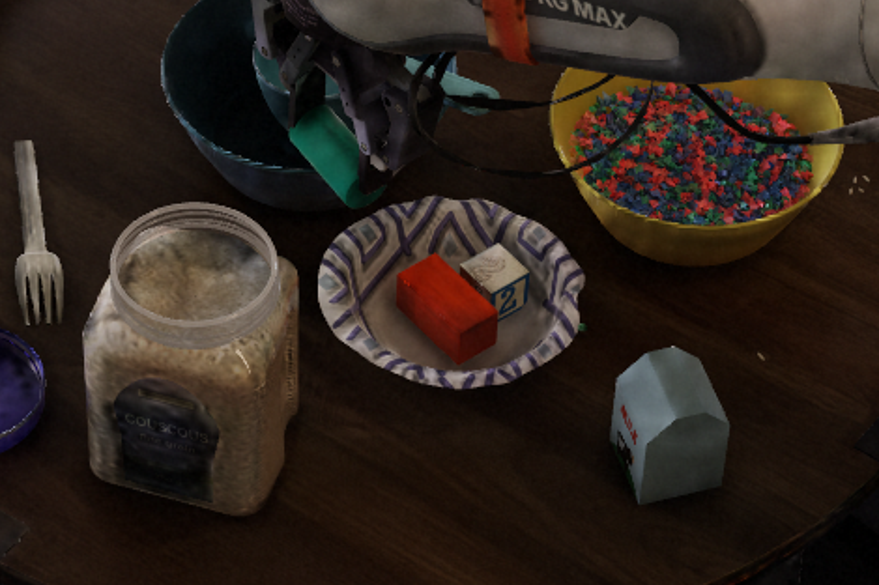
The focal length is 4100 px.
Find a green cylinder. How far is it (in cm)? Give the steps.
Pixel: (324, 129)
Endpoints: (303, 115), (375, 199)
Size in pixels = sqrt((375 - 303)^2 + (199 - 115)^2) = 111 px
Actual size: about 6.4 cm
Depth = focal length * actual size / size in pixels = 4100 * 6.4 / 111 = 236.4 cm
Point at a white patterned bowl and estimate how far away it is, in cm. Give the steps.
Pixel: (524, 346)
Endpoints: (318, 285), (575, 299)
Size in pixels = sqrt((575 - 318)^2 + (299 - 285)^2) = 257 px
Actual size: about 14.9 cm
Depth = focal length * actual size / size in pixels = 4100 * 14.9 / 257 = 237.7 cm
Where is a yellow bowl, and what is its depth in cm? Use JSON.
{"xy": [689, 249], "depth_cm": 240.9}
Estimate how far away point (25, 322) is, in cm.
238.0
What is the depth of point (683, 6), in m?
1.955
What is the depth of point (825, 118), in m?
2.464
